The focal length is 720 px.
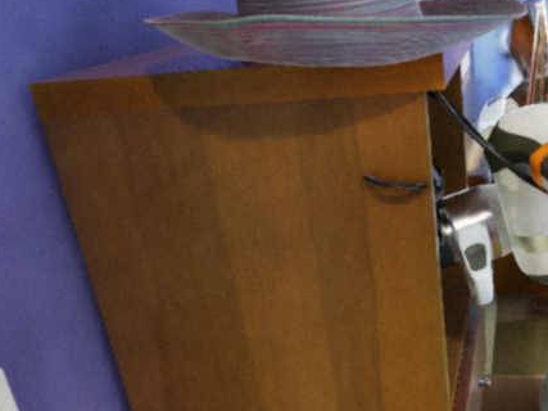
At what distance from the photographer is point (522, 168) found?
65.6 centimetres

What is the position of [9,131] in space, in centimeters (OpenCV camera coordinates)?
(-24.9, -6.6, 77.6)

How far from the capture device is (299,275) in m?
0.750

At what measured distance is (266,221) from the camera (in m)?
0.743

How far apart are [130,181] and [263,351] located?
0.730ft

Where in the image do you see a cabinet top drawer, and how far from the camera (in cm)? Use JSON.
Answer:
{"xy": [463, 397], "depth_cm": 79.8}

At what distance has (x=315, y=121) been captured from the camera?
0.694 metres

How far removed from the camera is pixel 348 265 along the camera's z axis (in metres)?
0.728

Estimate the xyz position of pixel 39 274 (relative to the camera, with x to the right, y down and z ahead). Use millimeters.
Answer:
(-235, 74, 791)

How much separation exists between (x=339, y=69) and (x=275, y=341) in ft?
0.972

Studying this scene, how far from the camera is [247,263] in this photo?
765mm

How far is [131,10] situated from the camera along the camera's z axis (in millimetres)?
1016

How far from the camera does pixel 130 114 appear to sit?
0.753m

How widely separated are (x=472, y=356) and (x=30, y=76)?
0.589m
